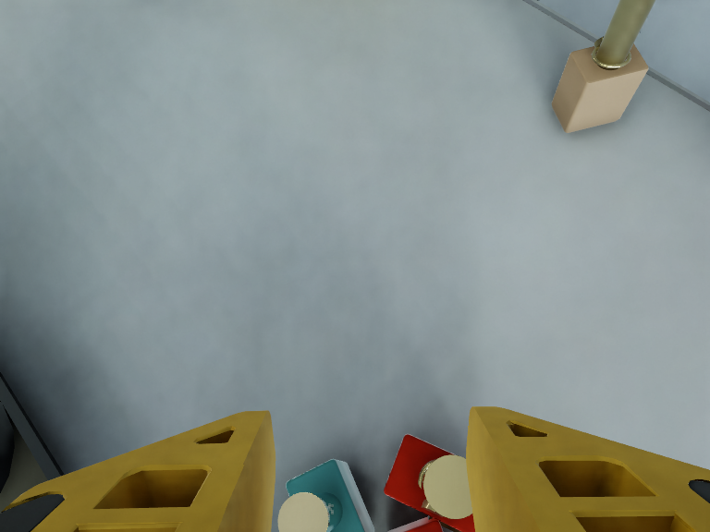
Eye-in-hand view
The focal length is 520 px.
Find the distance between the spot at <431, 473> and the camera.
I'd estimate 13.3cm.
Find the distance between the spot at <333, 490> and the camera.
I'd estimate 18.8cm.
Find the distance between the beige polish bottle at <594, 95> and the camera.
I'd estimate 25.4cm.
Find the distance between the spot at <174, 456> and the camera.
I'd estimate 7.0cm.
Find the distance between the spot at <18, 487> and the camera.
I'd estimate 21.7cm.
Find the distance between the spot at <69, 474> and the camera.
I'd estimate 6.6cm.
